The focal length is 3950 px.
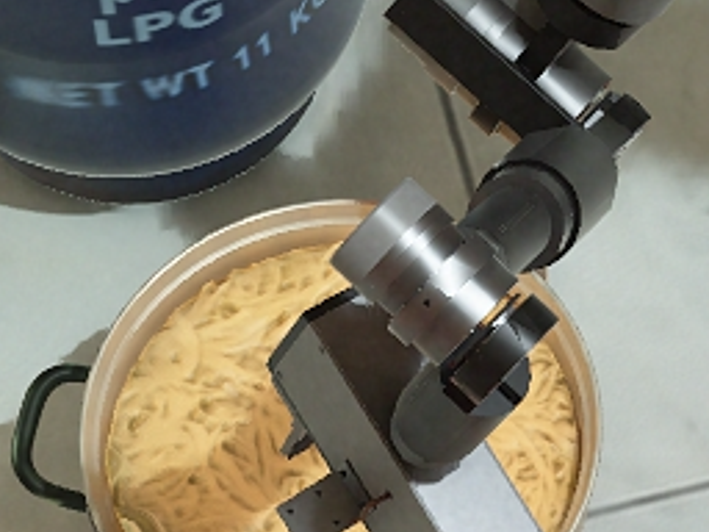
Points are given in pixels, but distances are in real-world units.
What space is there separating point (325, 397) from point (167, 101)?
0.455m

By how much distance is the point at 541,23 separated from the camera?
1994mm

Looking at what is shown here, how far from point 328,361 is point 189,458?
14.06 inches

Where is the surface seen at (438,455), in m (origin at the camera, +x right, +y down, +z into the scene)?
(0.038, 0.085, 1.769)

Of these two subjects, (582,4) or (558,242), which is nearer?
(558,242)

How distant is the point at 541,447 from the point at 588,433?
3.3 cm

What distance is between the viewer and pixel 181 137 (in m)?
2.292

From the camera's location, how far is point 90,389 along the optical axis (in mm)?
2146

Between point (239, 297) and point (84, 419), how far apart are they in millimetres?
122

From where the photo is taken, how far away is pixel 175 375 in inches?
85.85

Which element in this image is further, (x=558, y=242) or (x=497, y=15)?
(x=497, y=15)

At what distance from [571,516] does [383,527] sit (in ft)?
0.892

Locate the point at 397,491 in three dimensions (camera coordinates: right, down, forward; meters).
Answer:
(0.020, 0.104, 1.813)

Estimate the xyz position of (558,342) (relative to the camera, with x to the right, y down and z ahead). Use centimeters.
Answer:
(11.1, 4.2, 216.1)

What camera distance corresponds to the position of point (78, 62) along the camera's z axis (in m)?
2.206

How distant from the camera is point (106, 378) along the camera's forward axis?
2.161 m

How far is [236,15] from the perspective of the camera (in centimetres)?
220.1

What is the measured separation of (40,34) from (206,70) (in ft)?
0.345

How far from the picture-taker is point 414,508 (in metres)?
1.804

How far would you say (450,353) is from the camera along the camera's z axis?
1682mm
